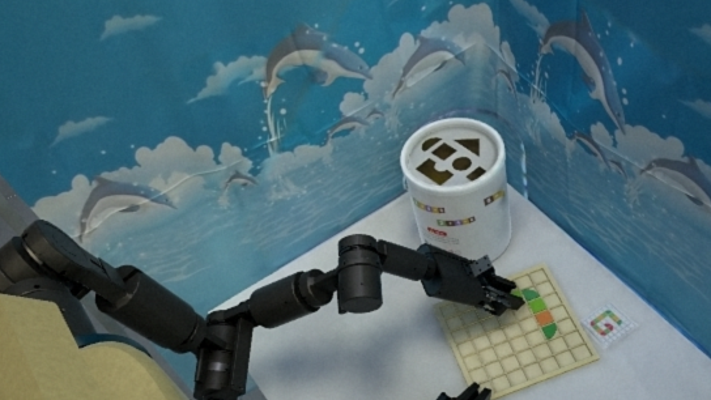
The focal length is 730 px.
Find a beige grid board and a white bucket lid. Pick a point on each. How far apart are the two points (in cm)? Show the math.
Beige grid board: pixel (498, 352), depth ≈ 124.9 cm
White bucket lid: pixel (494, 153), depth ≈ 124.3 cm
Offset across the image ≈ 34.0 cm
Depth offset = 124.9 - 124.3 = 0.6 cm
Distance = sqrt(offset across the image^2 + depth offset^2) = sqrt(34.0^2 + 0.6^2) = 34.0 cm
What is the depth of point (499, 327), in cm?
127.6
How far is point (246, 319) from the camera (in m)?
1.143
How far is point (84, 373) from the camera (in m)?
0.494
